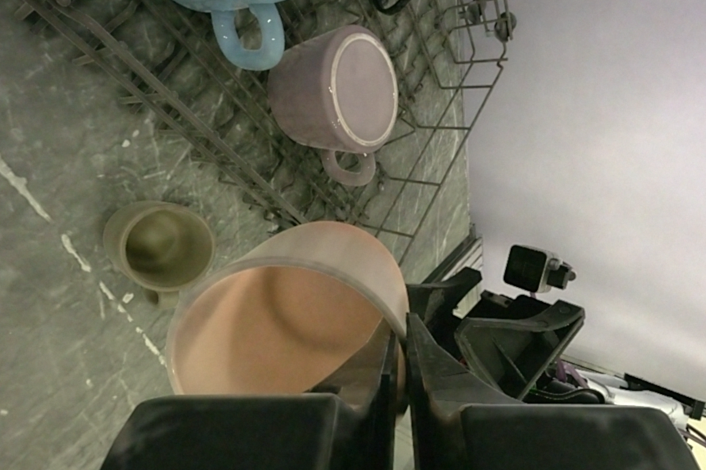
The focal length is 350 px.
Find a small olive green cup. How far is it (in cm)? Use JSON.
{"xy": [148, 252], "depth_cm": 28.9}
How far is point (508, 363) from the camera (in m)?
0.244
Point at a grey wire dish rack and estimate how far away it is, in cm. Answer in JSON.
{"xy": [289, 218], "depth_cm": 30.2}
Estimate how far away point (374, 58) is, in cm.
31.9
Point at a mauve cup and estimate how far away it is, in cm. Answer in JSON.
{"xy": [340, 107], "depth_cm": 29.8}
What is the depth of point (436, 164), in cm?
61.2
